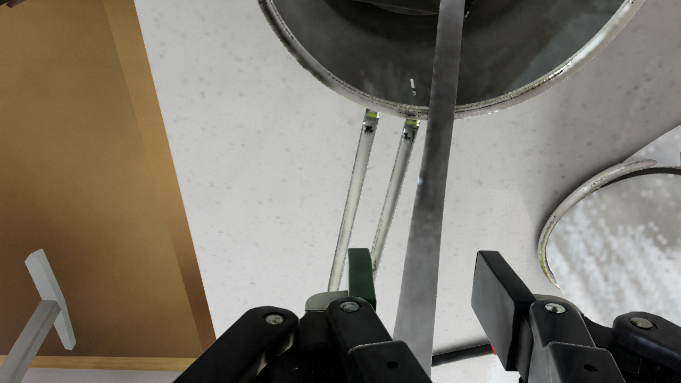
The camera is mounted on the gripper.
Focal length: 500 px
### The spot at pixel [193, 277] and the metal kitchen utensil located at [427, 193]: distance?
66.2 inches

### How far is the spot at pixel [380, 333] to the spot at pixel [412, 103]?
6.0 inches

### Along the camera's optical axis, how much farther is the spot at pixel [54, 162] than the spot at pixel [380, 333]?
54.8 inches

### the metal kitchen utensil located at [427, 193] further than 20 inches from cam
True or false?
false

